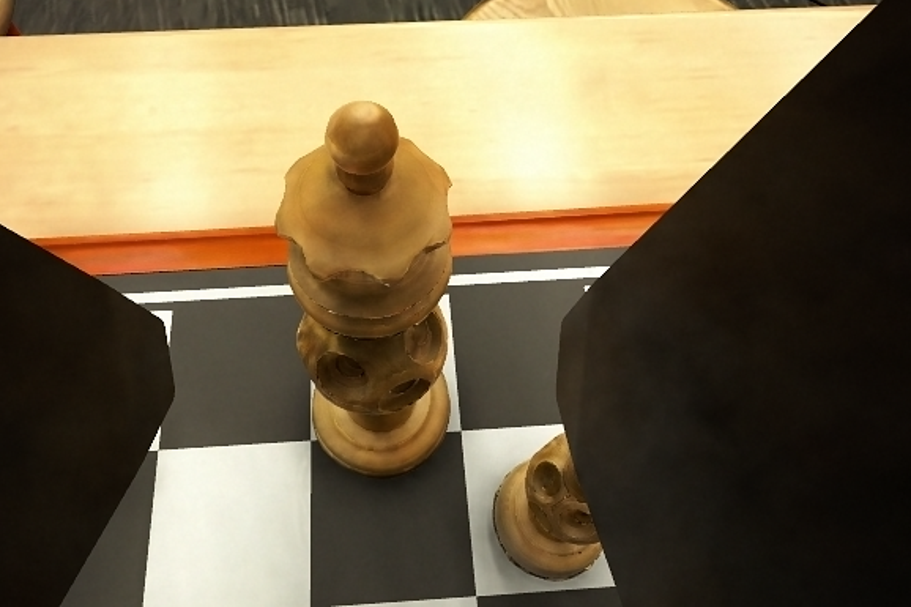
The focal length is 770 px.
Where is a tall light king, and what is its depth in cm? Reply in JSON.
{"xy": [360, 283], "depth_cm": 11.8}
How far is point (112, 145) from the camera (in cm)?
27.2
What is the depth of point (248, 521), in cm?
19.1
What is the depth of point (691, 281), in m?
0.054
